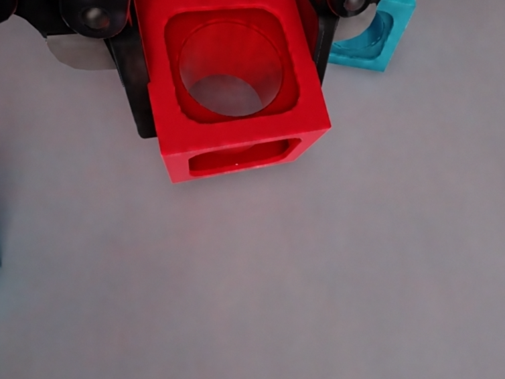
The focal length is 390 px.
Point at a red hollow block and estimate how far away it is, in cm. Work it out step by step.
Pixel: (259, 19)
Opposite edges: (148, 88), (310, 57)
Apparent span = sqrt((310 - 148)^2 + (88 - 57)^2) = 165 px
Actual span ≈ 4.4 cm
Depth = focal length * actual span / apparent span = 390 * 4.4 / 165 = 10.4 cm
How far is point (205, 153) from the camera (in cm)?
13.7
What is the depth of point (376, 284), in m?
0.156
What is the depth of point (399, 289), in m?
0.157
